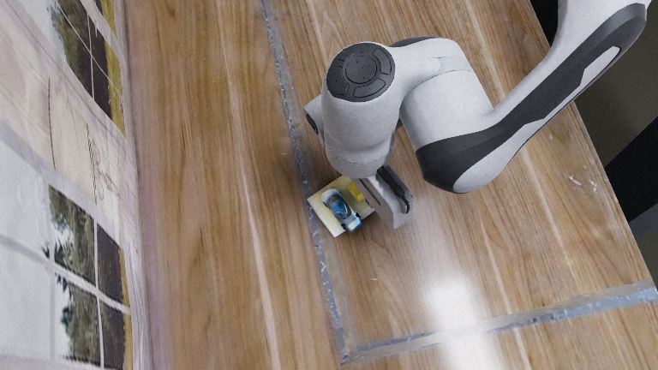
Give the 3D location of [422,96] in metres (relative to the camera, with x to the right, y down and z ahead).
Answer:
(0.100, -0.094, 0.586)

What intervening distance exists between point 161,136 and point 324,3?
0.39 meters

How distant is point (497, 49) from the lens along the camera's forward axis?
0.97 m

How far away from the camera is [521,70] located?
95.5 cm

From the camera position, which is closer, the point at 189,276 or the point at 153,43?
the point at 189,276

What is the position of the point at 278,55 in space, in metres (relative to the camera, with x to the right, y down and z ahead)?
(-0.089, -0.231, 0.983)

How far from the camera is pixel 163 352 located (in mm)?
792

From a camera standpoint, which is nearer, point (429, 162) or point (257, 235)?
point (429, 162)

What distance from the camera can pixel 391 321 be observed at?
2.619 ft

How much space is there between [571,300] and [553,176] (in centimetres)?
19.6

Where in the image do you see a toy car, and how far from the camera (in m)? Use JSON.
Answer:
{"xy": [343, 211], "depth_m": 0.836}

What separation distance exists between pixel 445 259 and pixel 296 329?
245mm

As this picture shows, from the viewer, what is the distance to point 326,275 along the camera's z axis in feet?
2.71

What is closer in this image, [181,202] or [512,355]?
[512,355]

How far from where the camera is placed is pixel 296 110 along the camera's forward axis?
93.9 centimetres

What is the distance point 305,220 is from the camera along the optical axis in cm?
86.2

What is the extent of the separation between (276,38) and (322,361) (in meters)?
0.56

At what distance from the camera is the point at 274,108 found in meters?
0.94
